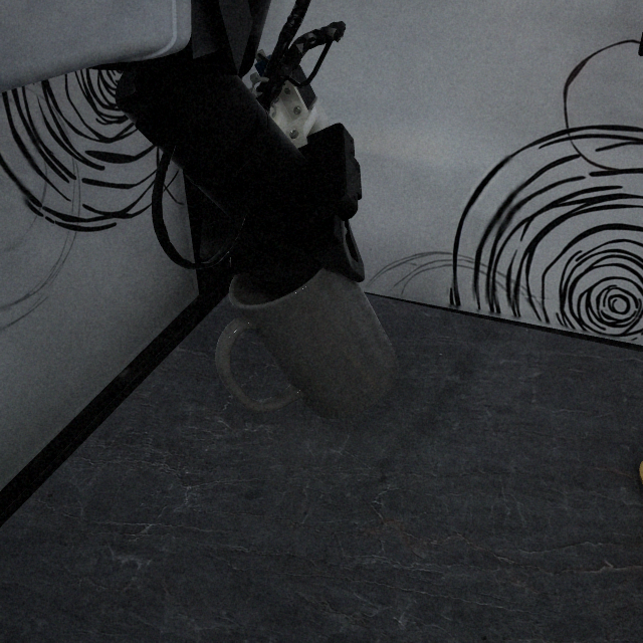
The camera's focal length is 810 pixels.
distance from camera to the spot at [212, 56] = 37.7 cm
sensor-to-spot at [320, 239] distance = 47.3 cm
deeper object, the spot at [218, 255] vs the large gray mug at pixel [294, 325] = The large gray mug at pixel [294, 325]
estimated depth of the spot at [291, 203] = 46.1 cm
